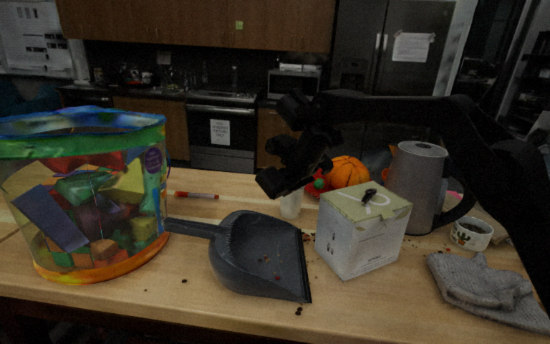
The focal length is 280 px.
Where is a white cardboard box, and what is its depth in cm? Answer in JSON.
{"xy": [369, 227], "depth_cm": 54.9}
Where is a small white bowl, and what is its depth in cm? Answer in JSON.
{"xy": [457, 230], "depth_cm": 70.2}
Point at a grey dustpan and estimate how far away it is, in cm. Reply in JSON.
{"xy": [226, 262], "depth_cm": 52.9}
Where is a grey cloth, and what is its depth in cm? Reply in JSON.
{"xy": [493, 294], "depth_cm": 53.1}
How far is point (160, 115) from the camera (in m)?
0.70
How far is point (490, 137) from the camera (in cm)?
34.7
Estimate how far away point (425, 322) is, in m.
0.51
